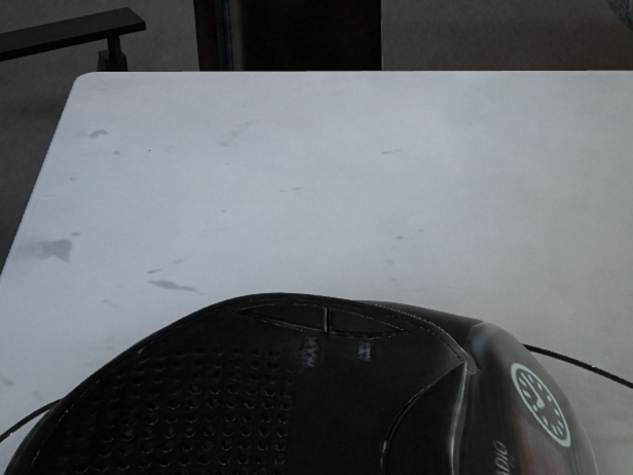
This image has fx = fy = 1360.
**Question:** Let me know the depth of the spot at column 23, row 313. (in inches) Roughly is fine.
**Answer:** Around 13 inches.

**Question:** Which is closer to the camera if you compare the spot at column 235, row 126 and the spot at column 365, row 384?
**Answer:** The spot at column 365, row 384.

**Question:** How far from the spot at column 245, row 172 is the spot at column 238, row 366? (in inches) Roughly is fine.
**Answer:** Around 7 inches.

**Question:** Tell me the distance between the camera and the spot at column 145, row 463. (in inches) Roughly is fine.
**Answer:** Around 8 inches.

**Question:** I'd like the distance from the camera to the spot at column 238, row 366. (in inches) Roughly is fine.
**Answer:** Around 9 inches.

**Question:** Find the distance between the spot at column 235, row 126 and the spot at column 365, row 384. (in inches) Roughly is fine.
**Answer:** Around 8 inches.

